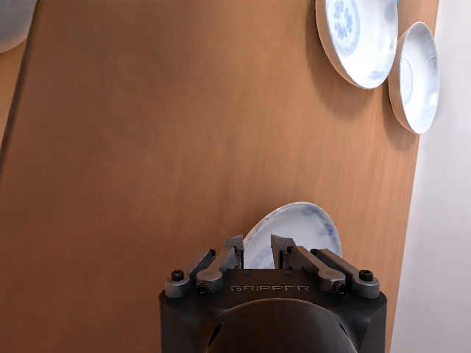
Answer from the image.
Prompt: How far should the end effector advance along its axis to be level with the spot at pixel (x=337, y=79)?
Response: 203 mm.

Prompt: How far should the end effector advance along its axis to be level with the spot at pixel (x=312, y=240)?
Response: 139 mm.

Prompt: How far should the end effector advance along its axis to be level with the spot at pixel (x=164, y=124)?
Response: 24 mm.

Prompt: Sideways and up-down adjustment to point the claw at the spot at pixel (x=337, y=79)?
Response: Move 132 mm to the right and 177 mm up to align with the spot at pixel (x=337, y=79).

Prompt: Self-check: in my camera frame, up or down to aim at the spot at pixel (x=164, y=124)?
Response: Go up to aim at the spot at pixel (x=164, y=124).

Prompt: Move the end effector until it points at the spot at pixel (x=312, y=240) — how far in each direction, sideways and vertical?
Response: Move 84 mm to the right and 49 mm down to align with the spot at pixel (x=312, y=240).

